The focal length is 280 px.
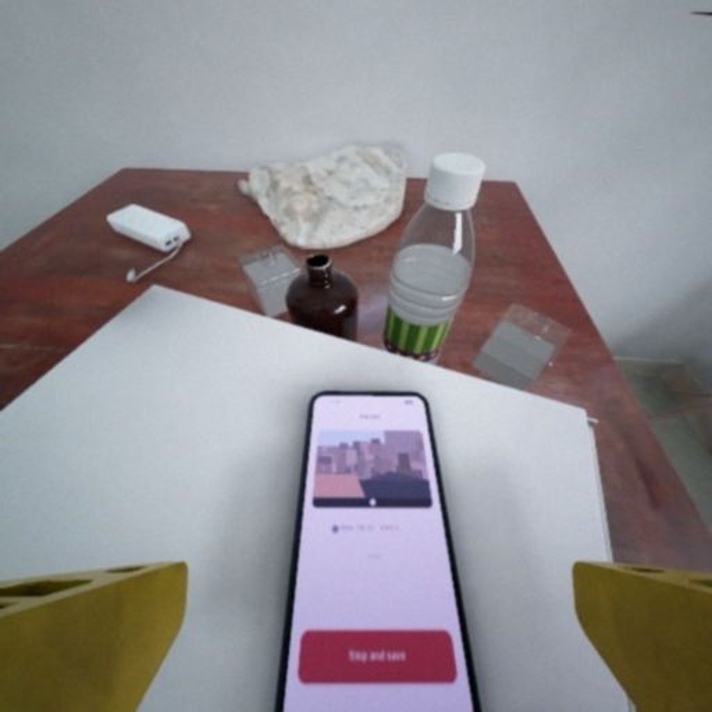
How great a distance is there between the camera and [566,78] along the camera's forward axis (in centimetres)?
55.4

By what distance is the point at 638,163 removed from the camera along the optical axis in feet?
2.149

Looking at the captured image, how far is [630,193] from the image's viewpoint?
0.707m

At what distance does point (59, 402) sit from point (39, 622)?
206 mm

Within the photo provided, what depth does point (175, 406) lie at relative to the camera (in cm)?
17.9

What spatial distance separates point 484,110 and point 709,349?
1.330m

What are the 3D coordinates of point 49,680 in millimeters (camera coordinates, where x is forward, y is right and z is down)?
(39, -43, 45)

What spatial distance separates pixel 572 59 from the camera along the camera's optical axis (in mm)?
533

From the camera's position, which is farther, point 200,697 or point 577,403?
point 577,403

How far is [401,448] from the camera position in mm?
156

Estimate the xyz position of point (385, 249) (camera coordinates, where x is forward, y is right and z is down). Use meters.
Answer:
(0.515, 0.055, -0.197)

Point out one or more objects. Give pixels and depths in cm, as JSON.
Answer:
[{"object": "clear plastic water bottle", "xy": [419, 299], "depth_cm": 21.7}, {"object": "white power bank", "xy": [162, 239], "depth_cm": 48.4}, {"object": "phone", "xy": [405, 605], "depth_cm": 11.6}, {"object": "irregular cream slab", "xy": [294, 202], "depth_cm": 54.4}, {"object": "clear square container", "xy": [518, 363], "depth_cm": 30.2}]

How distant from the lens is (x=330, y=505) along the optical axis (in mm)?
138

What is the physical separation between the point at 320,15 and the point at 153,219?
1.601 ft

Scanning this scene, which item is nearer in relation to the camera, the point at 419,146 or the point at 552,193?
the point at 419,146

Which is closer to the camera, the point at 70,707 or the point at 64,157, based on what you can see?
the point at 70,707

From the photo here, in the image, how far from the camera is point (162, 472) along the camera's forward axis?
15.5 centimetres
